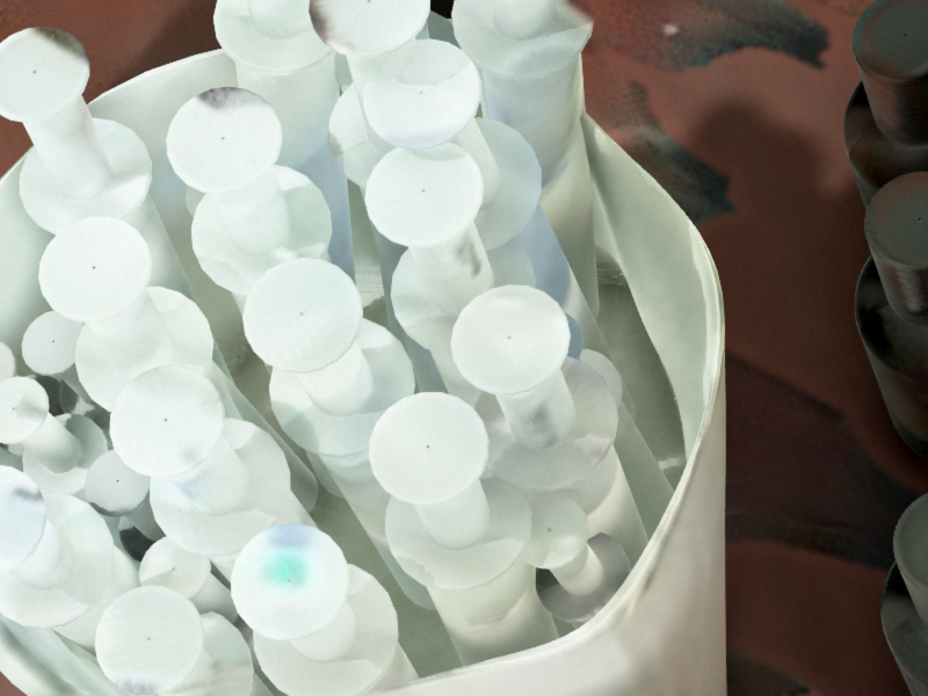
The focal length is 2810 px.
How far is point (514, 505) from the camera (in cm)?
48.0
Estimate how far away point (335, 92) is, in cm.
54.4
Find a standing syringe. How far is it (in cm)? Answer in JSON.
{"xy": [436, 488], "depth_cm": 44.8}
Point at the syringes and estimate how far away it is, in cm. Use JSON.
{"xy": [159, 403], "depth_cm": 46.3}
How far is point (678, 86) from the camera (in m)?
0.65
